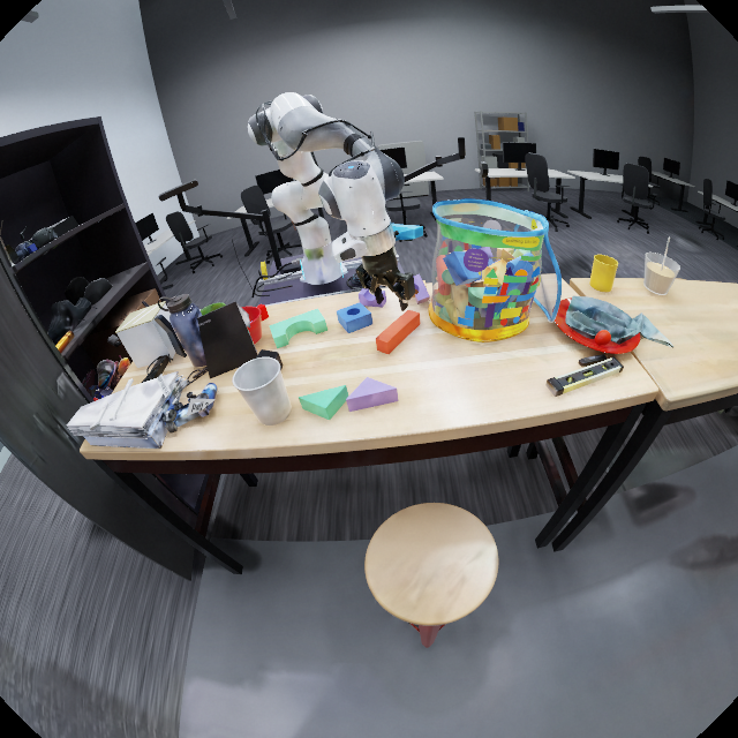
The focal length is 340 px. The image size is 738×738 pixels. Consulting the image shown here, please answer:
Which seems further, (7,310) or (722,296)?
(722,296)

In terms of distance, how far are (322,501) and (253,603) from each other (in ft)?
2.121

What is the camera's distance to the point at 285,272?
1.474 meters

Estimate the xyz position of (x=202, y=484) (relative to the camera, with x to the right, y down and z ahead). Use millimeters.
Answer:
(-952, 662, 1707)

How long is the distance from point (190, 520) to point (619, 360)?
1.929 meters

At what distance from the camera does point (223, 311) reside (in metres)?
0.768

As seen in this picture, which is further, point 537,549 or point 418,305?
point 537,549

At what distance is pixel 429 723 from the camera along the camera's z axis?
2.514 feet

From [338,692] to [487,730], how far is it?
61.1 centimetres

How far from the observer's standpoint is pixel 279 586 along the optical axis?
1319mm

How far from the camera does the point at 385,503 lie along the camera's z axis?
1602 millimetres

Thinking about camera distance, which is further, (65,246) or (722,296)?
(65,246)

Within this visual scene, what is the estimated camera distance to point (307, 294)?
1.326 metres

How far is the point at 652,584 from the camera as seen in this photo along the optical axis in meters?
0.938

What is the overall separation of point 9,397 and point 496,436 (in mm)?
1338

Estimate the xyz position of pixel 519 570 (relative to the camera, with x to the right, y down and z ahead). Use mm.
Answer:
(659, 881, 1208)

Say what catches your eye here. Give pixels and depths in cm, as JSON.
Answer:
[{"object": "white papers", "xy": [145, 409], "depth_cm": 68.3}, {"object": "toy block container", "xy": [509, 242], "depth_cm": 64.9}, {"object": "blue grey cloth", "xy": [595, 313], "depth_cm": 79.9}, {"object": "white cup", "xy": [260, 377], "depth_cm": 70.8}, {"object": "yellow cup", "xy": [608, 268], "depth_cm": 86.8}, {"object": "long red block", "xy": [404, 328], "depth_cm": 84.1}]

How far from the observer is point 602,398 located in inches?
24.16
